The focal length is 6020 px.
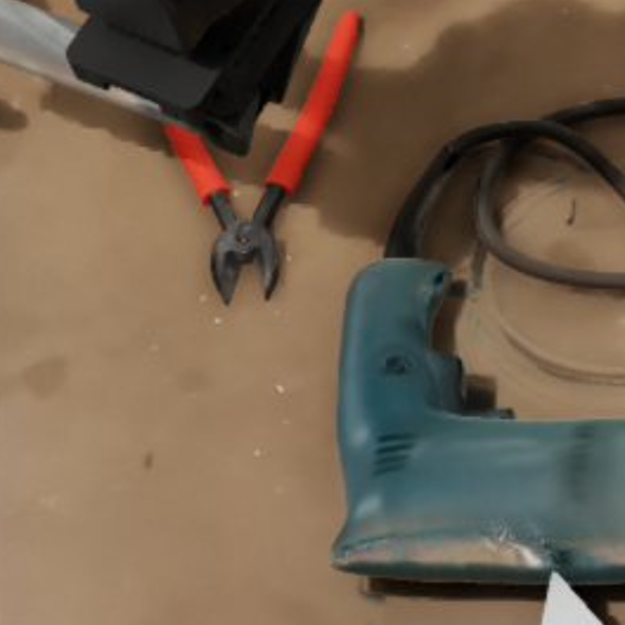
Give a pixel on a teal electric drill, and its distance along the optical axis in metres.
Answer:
(458, 517), 2.437 metres

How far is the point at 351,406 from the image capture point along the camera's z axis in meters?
2.50

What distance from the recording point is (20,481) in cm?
256.5

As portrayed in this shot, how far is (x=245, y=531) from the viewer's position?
99.32 inches

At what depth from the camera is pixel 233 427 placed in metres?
2.55

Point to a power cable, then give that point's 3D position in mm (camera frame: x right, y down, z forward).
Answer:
(557,121), at (105, -82, 2587)

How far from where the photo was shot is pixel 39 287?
2.62 m

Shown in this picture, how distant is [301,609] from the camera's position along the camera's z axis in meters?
2.50
